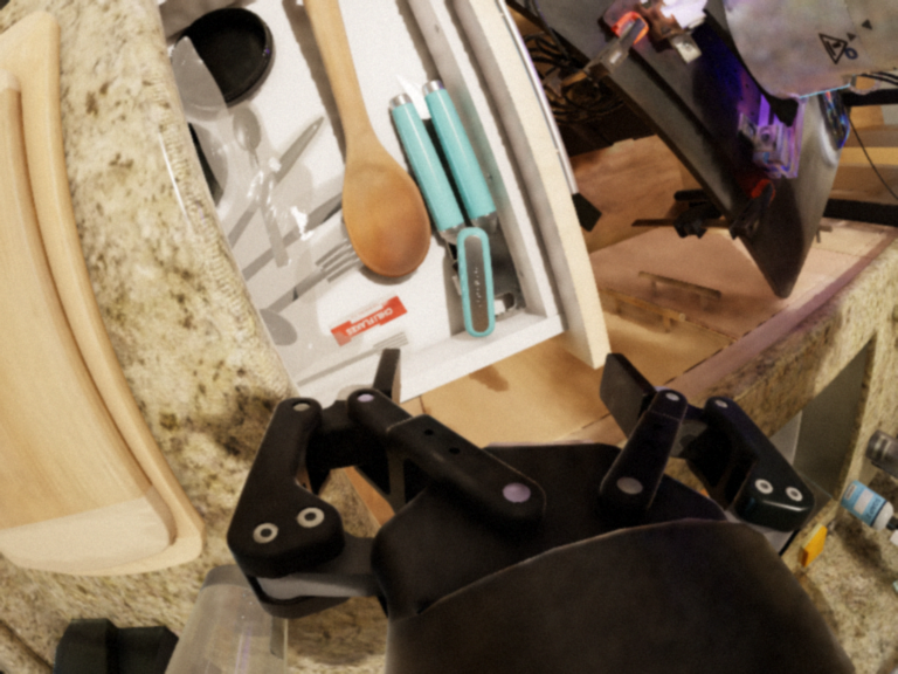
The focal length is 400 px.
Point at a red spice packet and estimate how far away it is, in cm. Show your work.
Pixel: (361, 317)
Endpoints: (341, 332), (400, 301)
Size in pixels = √((400 − 341)² + (332 − 301)²) = 67 px
Real size ≈ 5.9 cm
Distance = focal length × real size ÷ size in pixels = 400 × 5.9 ÷ 67 = 35.2 cm
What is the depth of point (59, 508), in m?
0.17
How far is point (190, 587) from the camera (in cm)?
24.5
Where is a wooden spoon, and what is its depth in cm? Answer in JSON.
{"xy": [389, 194], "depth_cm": 30.3}
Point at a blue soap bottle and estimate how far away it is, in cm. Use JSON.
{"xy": [868, 499], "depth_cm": 40.7}
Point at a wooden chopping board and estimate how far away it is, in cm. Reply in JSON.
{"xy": [182, 545], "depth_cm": 21.5}
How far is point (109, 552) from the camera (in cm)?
18.8
